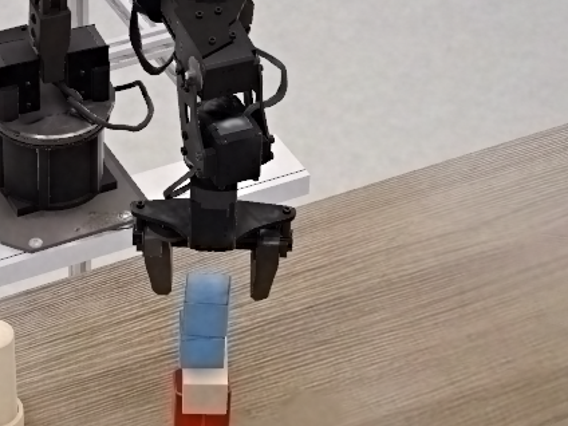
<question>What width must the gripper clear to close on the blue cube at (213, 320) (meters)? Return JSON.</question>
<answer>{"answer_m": 0.03}</answer>
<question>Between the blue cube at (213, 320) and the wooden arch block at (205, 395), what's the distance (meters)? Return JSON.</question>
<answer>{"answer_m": 0.06}</answer>
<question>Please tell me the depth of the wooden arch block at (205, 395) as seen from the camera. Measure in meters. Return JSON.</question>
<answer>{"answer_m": 1.36}</answer>
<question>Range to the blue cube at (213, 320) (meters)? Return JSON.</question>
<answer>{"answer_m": 1.33}</answer>
